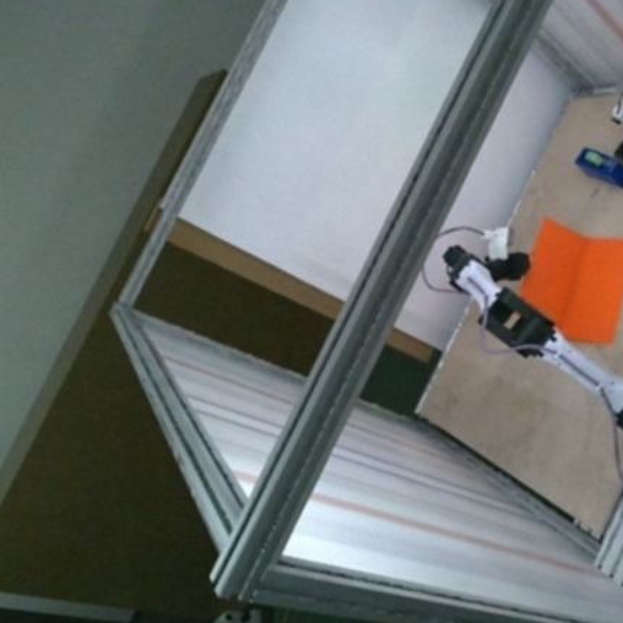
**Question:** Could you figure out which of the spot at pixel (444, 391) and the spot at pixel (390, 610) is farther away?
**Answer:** spot at pixel (444, 391)

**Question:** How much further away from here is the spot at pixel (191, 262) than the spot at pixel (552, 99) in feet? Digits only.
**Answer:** 4.1

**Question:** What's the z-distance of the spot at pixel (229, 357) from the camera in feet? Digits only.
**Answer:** 5.2

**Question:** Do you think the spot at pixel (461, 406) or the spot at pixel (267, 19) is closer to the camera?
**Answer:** spot at pixel (267, 19)

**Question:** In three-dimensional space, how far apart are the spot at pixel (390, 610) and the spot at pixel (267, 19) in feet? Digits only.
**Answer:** 4.2

